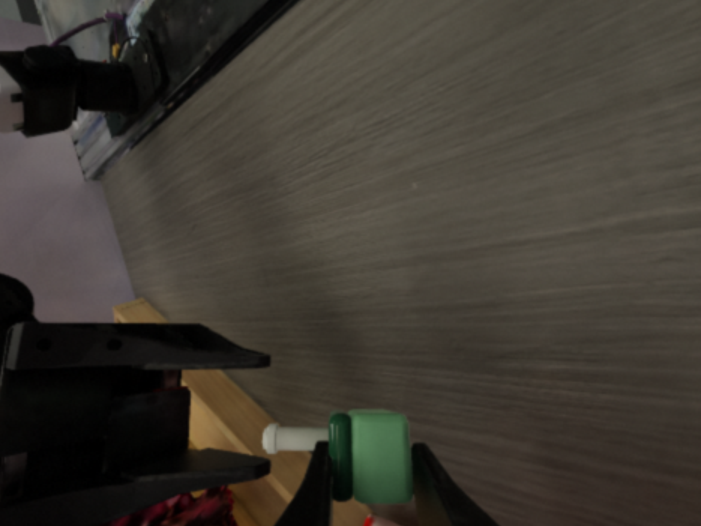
Measured in 3D, the distance from the point at (96, 445) to the green block at (377, 459) is 17.9 centimetres.
The camera sees the green block at (377, 459) at a depth of 12.9 centimetres.
The segment joining the point at (246, 343) and the point at (3, 415) has a length of 31.5 centimetres.
The scene depth at the point at (3, 415) is 16.3 centimetres.
In the depth comparison of the point at (442, 305) and the point at (96, 445), the closer one is the point at (96, 445).
In the real scene, the point at (442, 305) and the point at (400, 57) are separated by 18.6 centimetres, point to point.
The range from the camera to the point at (400, 57) is 25.7 centimetres.
Measured point to point, the point at (155, 54) and the point at (433, 194) are 39.1 centimetres apart.
